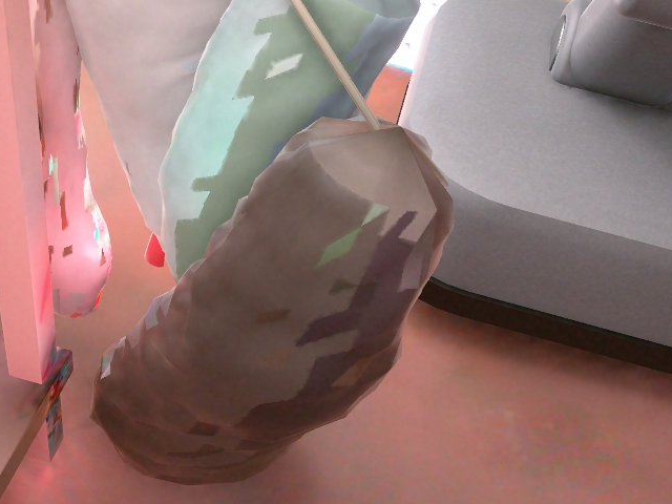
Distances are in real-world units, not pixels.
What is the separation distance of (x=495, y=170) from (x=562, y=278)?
16.4cm

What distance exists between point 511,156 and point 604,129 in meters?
0.16

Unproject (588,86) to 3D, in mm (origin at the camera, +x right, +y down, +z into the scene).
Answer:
(353, -231, 1257)

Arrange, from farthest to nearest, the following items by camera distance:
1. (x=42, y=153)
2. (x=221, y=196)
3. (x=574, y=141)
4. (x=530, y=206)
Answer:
(x=574, y=141)
(x=530, y=206)
(x=42, y=153)
(x=221, y=196)

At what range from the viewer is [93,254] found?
95.3 cm

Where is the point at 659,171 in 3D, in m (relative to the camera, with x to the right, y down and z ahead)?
(0.418, -0.104, 1.159)

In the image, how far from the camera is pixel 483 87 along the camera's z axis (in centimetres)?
123.3

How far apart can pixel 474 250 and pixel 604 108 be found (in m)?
0.30

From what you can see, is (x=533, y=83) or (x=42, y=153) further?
(x=533, y=83)

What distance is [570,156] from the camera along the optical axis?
114.9 cm

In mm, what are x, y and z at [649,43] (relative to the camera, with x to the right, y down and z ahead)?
(364, -242, 1044)

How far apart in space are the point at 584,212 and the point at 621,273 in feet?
0.30

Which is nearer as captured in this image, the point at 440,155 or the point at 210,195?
the point at 210,195

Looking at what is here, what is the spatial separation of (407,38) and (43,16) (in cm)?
121.1

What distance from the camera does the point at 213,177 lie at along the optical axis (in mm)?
644

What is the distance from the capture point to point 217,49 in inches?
23.94

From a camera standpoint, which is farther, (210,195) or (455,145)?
(455,145)

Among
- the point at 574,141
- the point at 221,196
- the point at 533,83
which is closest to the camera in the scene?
the point at 221,196

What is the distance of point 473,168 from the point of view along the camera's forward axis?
111.9 centimetres

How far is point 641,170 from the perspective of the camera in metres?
1.15

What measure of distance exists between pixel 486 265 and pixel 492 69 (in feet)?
0.99

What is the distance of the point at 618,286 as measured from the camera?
1.13 meters

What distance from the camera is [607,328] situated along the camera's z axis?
3.868ft
